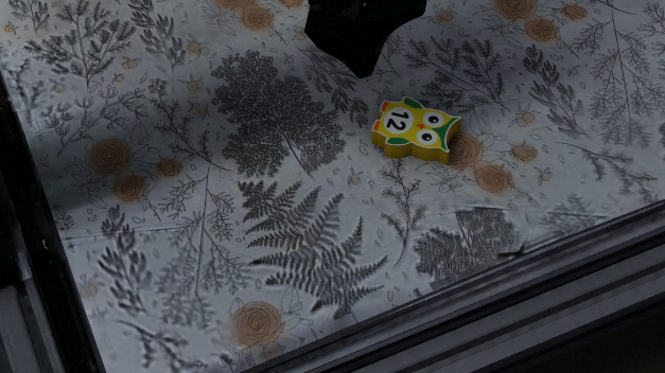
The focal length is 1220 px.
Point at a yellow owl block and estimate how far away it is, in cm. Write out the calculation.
Position in the image: (424, 134)
Opposite edges: (377, 119), (447, 144)
Size in pixels = √((447 − 377)² + (144 − 119)²) = 74 px
Real size ≈ 6.5 cm
Distance from the camera = focal length × real size / size in pixels = 1220 × 6.5 / 74 = 107.2 cm
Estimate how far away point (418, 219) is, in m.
1.014
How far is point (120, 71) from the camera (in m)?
1.139
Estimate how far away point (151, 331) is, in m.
0.969
